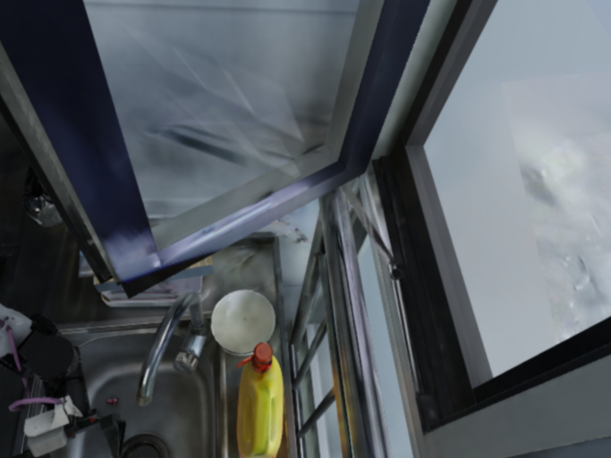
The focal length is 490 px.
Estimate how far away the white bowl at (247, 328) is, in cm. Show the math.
Actual size ≈ 12.2 cm
Edges: (216, 341), (269, 301)
Apparent size = sqrt((269 - 216)^2 + (341 - 301)^2) = 66 px
Depth = focal length * actual size / apparent size = 490 * 12.2 / 66 = 90.6 cm
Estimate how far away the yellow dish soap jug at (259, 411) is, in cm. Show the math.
Actual size ≈ 6.8 cm
Edges: (238, 411), (282, 411)
Apparent size = 282 - 238 = 44 px
Depth = focal length * actual size / apparent size = 490 * 6.8 / 44 = 75.7 cm
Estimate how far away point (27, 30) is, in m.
0.288
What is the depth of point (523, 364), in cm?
46.1
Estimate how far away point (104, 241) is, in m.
0.496
